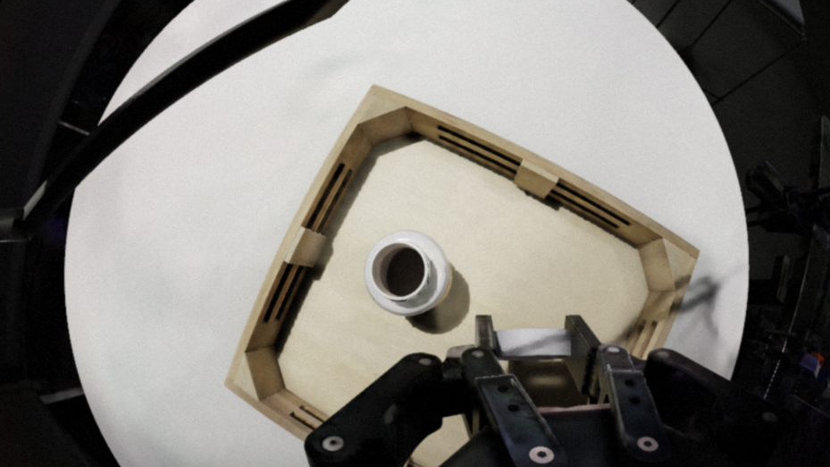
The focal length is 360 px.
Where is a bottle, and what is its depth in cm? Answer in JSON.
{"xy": [403, 268], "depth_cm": 29.9}
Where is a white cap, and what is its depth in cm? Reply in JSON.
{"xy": [548, 338], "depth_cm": 14.5}
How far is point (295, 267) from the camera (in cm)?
28.0
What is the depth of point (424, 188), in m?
0.306
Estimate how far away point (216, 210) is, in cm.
31.4
